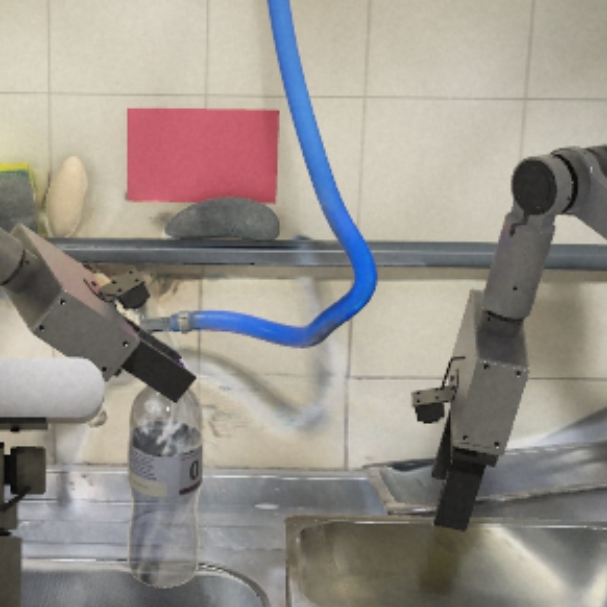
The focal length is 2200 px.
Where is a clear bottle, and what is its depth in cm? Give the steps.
Position in the image: (151, 466)
Opposite edges: (129, 485), (199, 488)
Apparent size = sqrt((199 - 129)**2 + (488 - 485)**2) = 70 px
Actual size ~ 6.1 cm
Distance from the camera = focal length * actual size / apparent size = 2200 * 6.1 / 70 = 191.7 cm
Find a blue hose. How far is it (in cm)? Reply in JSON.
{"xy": [278, 1], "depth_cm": 200.7}
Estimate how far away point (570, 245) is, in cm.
218.6
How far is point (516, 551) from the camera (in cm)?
207.7
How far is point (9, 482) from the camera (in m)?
1.545
